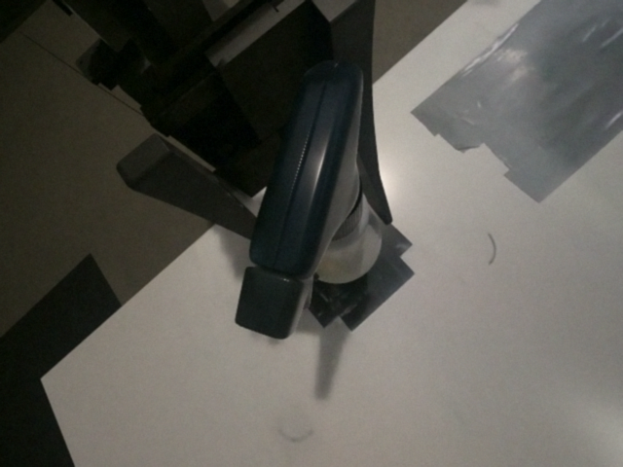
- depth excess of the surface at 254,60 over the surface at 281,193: 2.6 centimeters
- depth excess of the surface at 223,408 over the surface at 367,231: 12.7 centimeters
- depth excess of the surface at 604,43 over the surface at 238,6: 21.1 centimeters
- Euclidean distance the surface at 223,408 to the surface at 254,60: 35.9 centimeters
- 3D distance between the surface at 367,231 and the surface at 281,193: 11.5 centimeters
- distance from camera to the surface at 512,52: 31.2 centimeters
